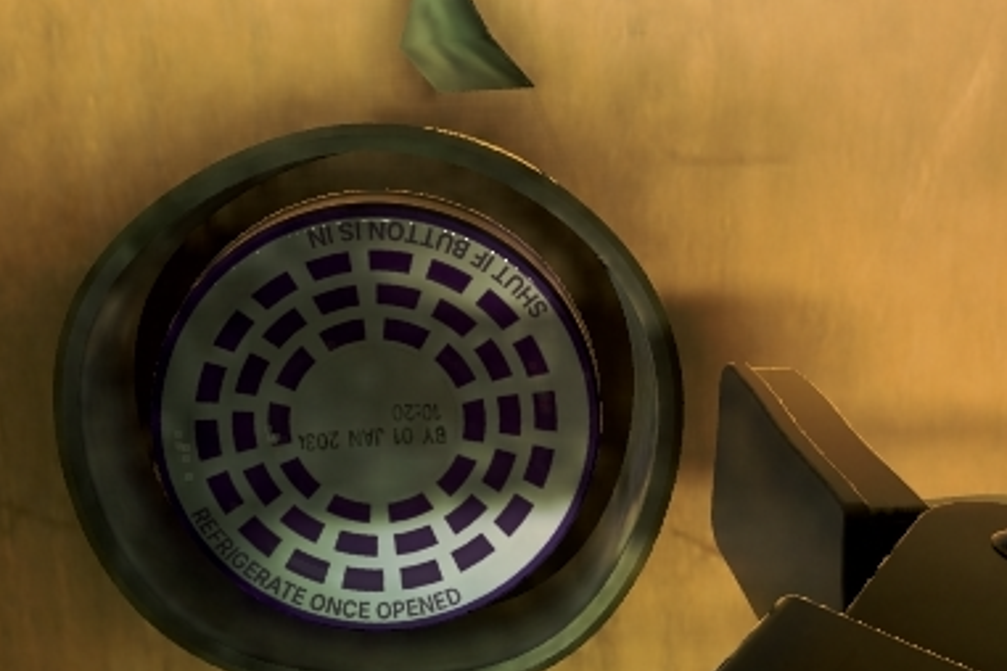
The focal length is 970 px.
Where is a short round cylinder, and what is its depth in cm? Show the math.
Position in the image: (286, 643)
Edge pixels: (52, 412), (684, 412)
Size in pixels = 684 - 52 = 632 px
Real size ≈ 8.2 cm
Depth = focal length × real size / size in pixels = 970 × 8.2 / 632 = 12.6 cm
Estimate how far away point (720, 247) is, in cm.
14.5
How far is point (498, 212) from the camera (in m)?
0.145
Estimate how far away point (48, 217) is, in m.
0.145
